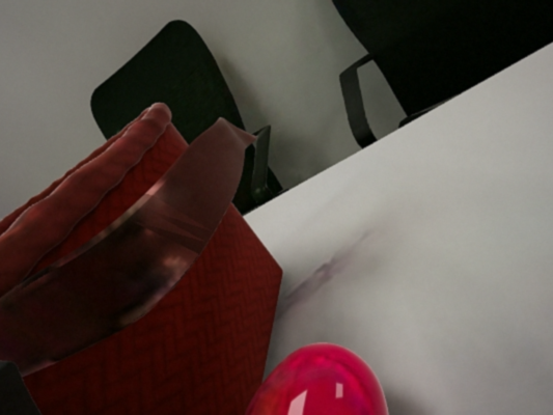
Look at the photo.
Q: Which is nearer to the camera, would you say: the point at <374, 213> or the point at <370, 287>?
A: The point at <370, 287> is closer to the camera.
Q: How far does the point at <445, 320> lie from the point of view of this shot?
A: Approximately 18.6cm.
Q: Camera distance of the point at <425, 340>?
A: About 18.4cm from the camera.
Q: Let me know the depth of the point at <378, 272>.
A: The camera is 24.0cm from the point at <378, 272>.
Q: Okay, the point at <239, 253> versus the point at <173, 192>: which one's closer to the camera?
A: The point at <173, 192> is nearer the lens.
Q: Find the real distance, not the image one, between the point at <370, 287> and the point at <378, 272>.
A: Close to 1.3cm.
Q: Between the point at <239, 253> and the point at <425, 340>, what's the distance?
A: Straight line: 12.9cm.
